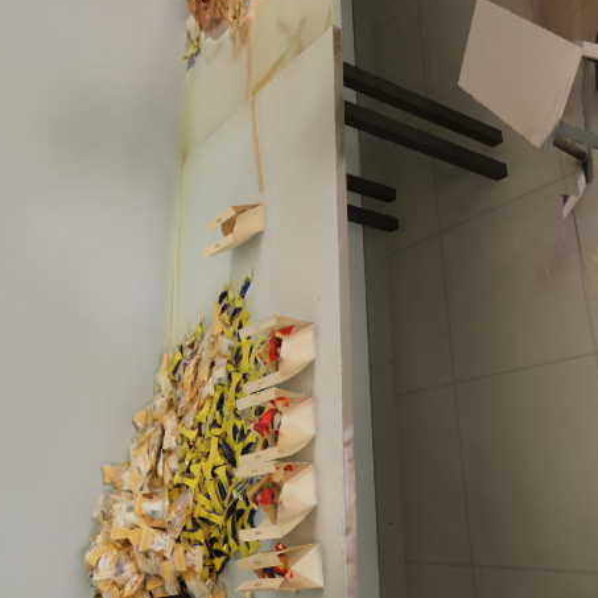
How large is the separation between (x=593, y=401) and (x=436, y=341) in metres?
0.542

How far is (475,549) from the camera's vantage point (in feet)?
5.723

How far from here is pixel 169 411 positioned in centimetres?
153.3

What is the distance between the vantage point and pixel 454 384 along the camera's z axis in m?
1.874

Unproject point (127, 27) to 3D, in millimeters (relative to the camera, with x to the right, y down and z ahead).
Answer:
(-493, -783, 1872)

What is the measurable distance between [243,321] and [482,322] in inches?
29.76

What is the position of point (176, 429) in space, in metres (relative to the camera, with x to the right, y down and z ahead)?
(-0.257, 0.273, 1.491)

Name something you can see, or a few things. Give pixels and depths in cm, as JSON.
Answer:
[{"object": "pale beige square panel", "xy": [499, 74], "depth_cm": 125.4}, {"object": "beige box", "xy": [312, 574], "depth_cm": 105.9}]

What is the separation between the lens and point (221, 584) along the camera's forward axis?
1.286m

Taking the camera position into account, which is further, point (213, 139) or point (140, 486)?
point (213, 139)

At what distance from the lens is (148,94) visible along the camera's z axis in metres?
1.859

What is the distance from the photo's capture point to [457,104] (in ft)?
6.590

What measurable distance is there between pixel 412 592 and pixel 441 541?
0.181 m

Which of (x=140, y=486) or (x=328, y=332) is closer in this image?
(x=328, y=332)

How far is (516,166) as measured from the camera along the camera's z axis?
5.816 feet

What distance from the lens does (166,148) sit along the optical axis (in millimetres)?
1852

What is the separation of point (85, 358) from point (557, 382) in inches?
44.09

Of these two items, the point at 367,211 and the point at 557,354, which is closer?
the point at 557,354
